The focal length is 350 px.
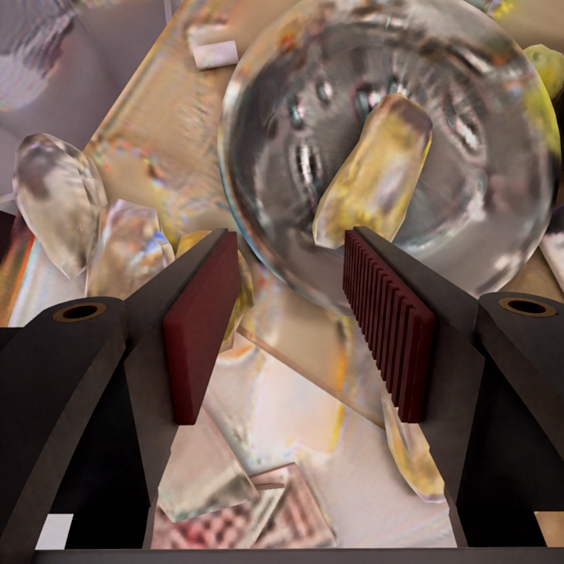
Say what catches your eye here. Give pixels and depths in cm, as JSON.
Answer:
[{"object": "wrapped sweet", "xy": [384, 169], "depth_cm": 15.4}]

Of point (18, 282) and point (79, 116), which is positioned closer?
point (18, 282)

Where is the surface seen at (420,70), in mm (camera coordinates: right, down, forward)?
(69, -106, 178)

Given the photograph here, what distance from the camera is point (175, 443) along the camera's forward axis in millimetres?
151

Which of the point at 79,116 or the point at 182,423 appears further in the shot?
the point at 79,116

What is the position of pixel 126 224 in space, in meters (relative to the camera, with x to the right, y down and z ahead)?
(-0.064, -0.023, 0.146)

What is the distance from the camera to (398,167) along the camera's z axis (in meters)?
0.155

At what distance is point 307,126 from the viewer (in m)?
0.173

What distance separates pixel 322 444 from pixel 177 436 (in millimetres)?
63

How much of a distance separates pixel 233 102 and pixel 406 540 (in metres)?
0.203

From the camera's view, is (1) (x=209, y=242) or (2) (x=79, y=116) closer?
(1) (x=209, y=242)

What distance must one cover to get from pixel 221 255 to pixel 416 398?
0.056 meters

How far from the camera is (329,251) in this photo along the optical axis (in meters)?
0.166

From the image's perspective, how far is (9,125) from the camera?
0.314m

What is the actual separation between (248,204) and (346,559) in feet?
0.462

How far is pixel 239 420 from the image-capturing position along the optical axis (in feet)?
0.515

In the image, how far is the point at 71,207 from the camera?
0.148m

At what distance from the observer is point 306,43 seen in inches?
6.69
